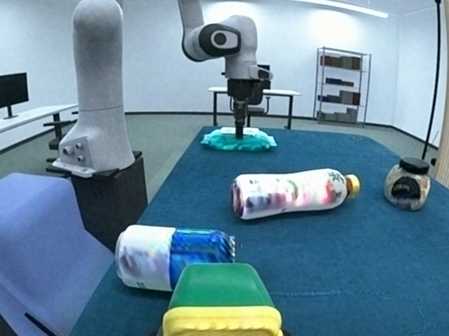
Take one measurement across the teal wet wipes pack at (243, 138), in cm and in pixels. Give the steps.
Real size ≈ 20.6 cm
Endpoints: (204, 137), (274, 140)
Size in the image = √((274 − 204)² + (140 − 137)²) = 70 px
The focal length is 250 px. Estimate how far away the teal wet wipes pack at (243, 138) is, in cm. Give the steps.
Distance from the camera = focal length × real size / size in the image = 250 × 20.6 / 70 = 73.6 cm
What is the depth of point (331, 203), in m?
0.361
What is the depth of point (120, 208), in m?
0.540
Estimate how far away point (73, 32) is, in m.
0.391
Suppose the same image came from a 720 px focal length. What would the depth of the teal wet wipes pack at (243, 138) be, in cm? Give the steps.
Distance from the camera = focal length × real size / size in the image = 720 × 20.6 / 70 = 211.9 cm
